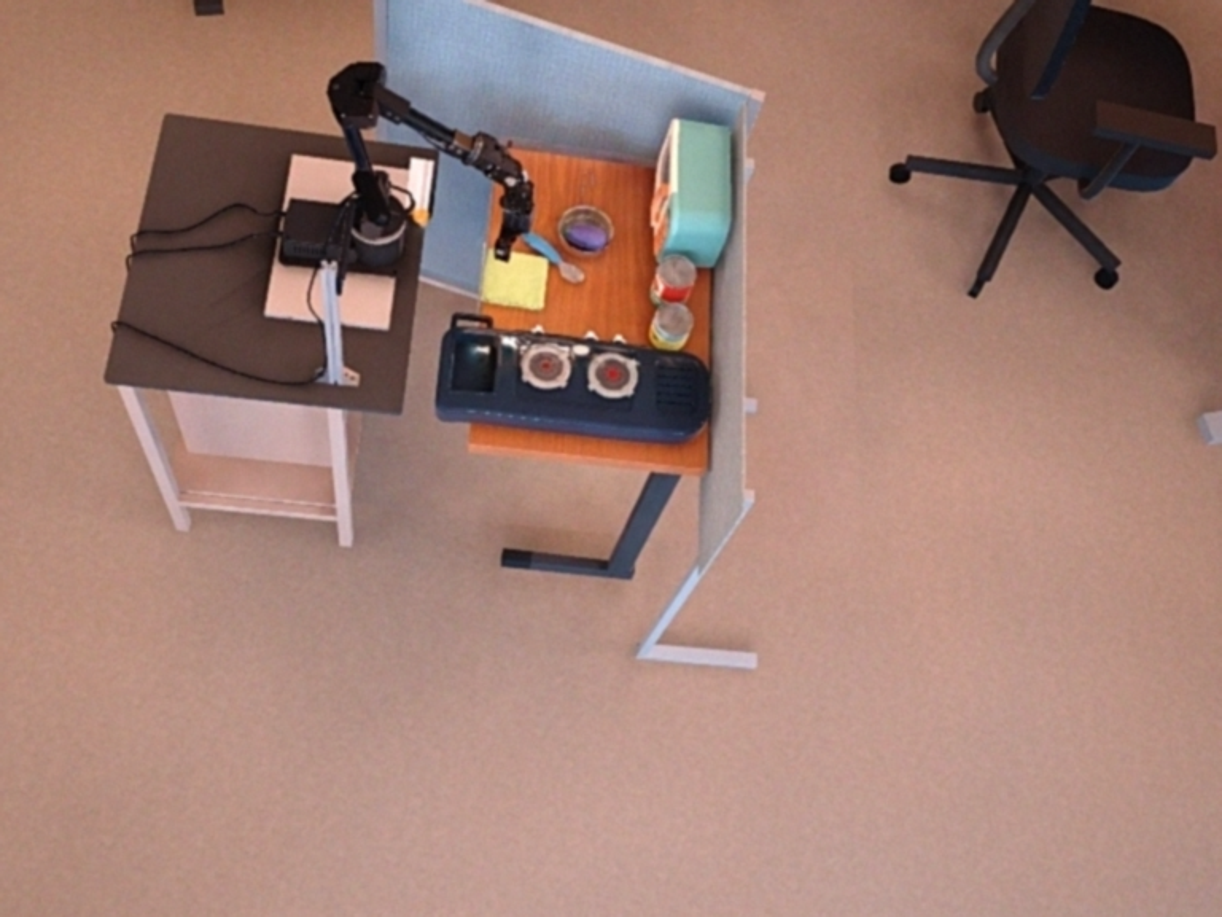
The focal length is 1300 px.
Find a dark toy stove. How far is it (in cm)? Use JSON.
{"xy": [614, 374], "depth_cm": 214.9}
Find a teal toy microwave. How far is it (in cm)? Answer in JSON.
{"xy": [696, 212], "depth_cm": 217.9}
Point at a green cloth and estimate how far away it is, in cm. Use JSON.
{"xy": [502, 280], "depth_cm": 223.3}
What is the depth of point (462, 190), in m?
2.71
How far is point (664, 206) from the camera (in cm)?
226.0
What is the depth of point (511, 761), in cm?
263.0
